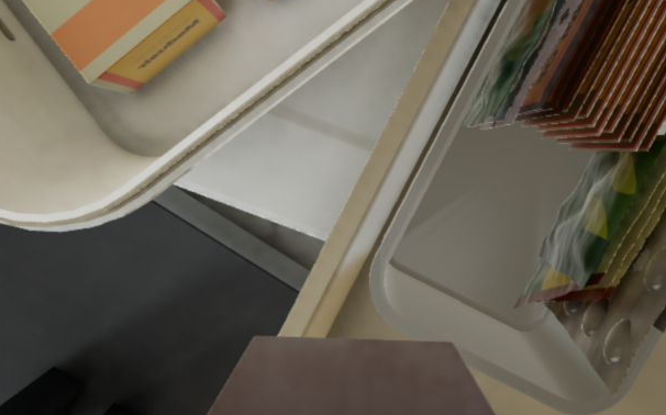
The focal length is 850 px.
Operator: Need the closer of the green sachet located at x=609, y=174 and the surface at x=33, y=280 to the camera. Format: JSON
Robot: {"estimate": "green sachet located at x=609, y=174"}
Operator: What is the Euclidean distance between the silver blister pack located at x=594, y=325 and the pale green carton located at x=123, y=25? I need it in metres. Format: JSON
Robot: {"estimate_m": 0.169}
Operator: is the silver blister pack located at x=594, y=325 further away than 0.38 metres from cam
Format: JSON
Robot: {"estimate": false}
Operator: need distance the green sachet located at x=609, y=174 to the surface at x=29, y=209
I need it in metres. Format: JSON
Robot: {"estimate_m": 0.176}
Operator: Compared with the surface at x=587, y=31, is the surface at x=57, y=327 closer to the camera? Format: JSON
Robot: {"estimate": false}
